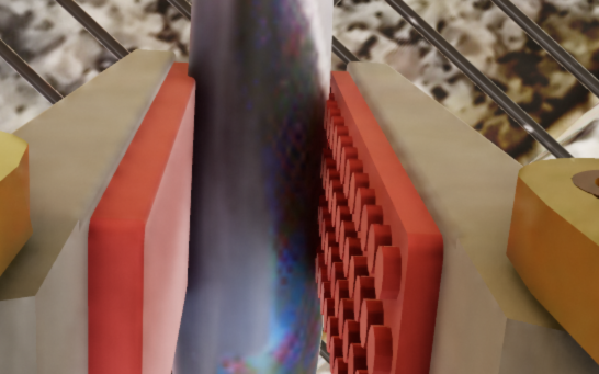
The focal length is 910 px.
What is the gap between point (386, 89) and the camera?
0.088 m

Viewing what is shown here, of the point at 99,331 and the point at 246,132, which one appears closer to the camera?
the point at 99,331

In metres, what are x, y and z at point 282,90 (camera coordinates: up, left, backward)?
(0.010, 0.002, -0.091)

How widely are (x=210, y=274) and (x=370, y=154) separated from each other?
0.032 metres

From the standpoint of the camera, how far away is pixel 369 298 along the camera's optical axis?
0.061 metres

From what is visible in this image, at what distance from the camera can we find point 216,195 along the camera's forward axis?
0.303 feet

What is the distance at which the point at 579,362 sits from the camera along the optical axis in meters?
0.037

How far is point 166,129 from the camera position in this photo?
0.230 feet

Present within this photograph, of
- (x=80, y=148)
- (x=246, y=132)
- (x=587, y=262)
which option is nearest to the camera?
(x=587, y=262)

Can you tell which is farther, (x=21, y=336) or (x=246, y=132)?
(x=246, y=132)

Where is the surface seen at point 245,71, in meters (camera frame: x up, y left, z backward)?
(0.011, 0.005, -0.090)

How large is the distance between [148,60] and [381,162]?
39mm

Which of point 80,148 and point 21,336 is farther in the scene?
point 80,148

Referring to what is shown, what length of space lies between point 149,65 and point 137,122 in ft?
0.078

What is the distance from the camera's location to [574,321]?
0.115ft

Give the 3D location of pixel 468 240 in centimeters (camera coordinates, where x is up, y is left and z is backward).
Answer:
(-0.3, -0.9, -4.7)

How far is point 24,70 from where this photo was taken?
9.40 inches

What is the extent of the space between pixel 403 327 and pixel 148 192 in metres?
0.017

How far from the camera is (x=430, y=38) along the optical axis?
0.248 metres

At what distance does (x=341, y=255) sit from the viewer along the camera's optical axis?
0.238ft

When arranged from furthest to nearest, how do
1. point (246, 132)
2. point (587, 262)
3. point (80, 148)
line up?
point (246, 132) > point (80, 148) > point (587, 262)

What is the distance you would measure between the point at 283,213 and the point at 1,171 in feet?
0.189

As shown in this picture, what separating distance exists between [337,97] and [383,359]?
4.5 cm
